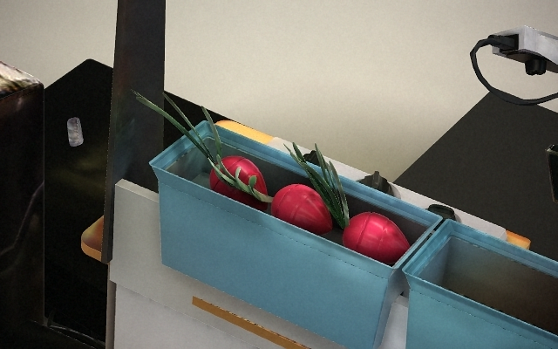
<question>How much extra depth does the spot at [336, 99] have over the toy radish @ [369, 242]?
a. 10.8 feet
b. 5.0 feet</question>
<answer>b</answer>
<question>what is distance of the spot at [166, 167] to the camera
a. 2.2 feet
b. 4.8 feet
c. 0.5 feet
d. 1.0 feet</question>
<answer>b</answer>
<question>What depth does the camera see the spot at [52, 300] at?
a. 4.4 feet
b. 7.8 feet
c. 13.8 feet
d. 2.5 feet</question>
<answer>b</answer>
